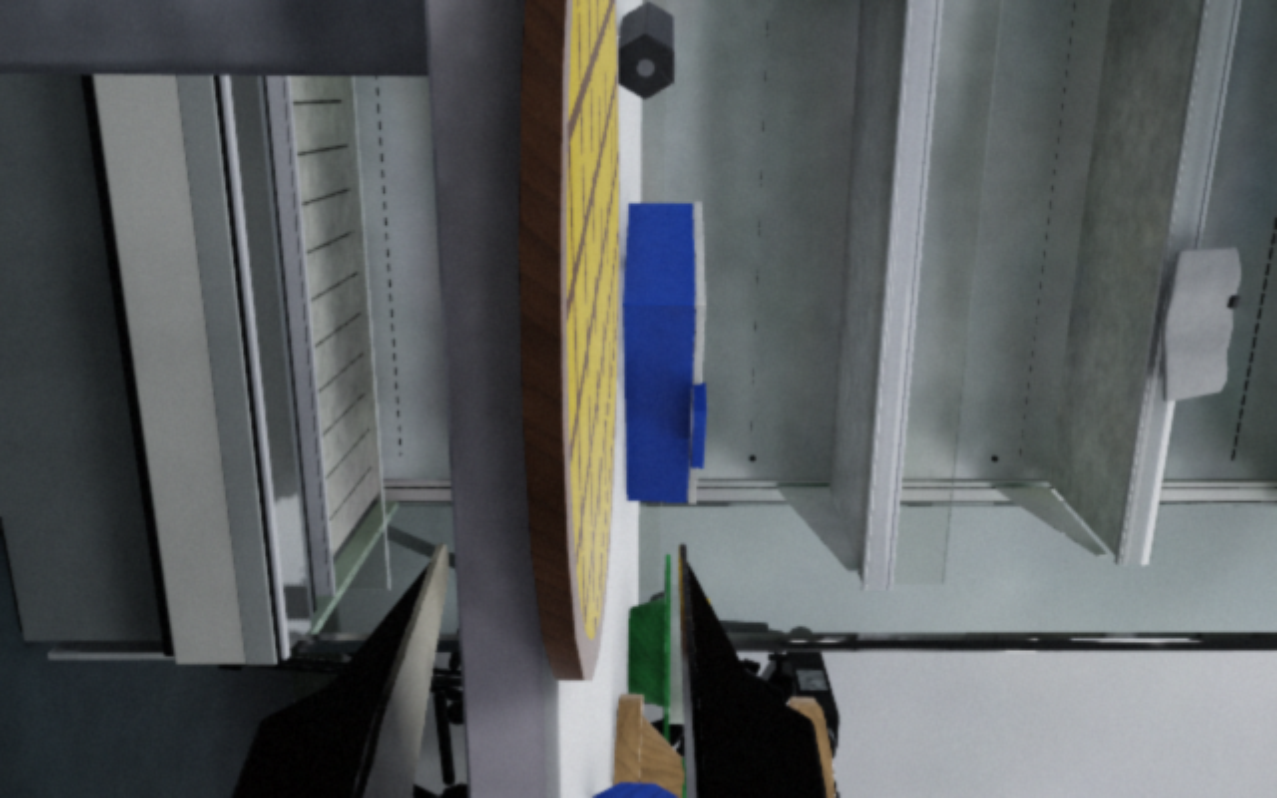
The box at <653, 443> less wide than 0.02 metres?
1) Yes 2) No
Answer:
2) No
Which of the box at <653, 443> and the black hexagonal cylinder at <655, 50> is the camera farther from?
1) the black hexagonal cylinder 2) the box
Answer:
2) the box
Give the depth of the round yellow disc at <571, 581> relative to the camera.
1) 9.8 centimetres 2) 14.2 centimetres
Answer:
2) 14.2 centimetres
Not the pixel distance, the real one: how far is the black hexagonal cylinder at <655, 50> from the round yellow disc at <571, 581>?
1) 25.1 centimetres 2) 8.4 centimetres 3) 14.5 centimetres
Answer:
1) 25.1 centimetres
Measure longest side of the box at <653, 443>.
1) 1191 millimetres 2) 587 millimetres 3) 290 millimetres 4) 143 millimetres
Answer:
4) 143 millimetres
